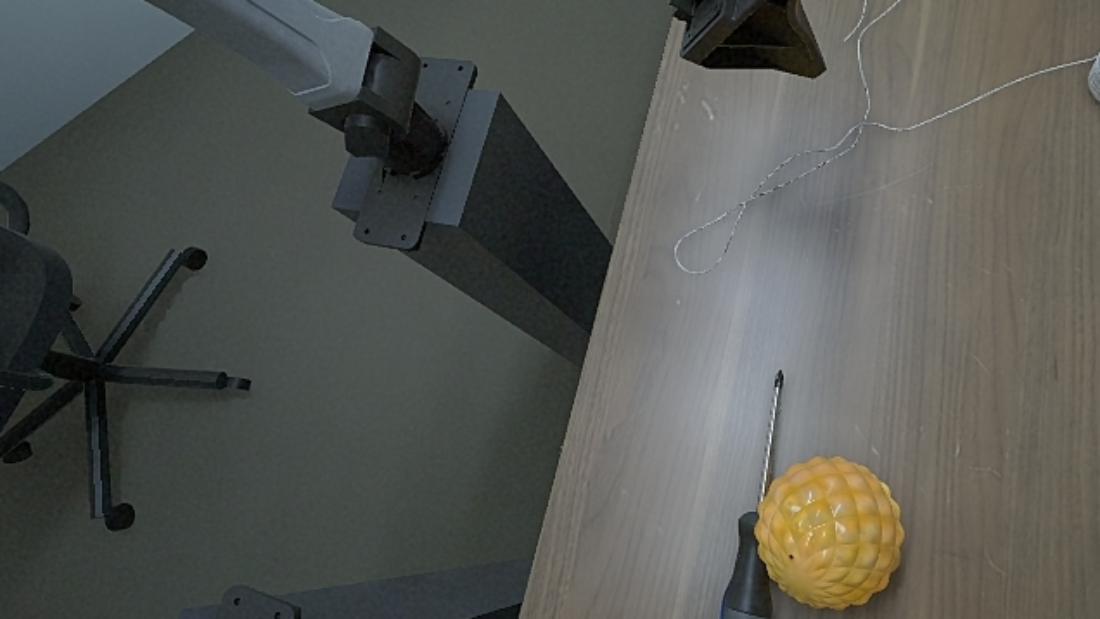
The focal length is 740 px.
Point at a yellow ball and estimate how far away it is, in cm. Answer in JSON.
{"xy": [839, 552], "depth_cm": 42.8}
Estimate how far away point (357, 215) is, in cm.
72.5
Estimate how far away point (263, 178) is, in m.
1.884
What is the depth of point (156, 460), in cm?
166.9
